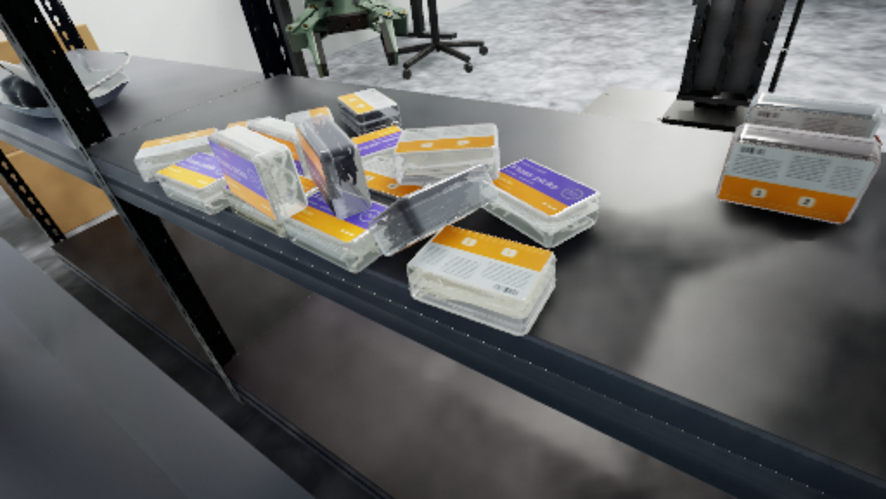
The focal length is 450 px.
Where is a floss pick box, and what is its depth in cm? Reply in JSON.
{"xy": [452, 279], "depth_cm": 28.2}
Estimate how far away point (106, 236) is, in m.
1.39
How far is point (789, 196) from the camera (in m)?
0.34
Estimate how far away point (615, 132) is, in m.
0.49
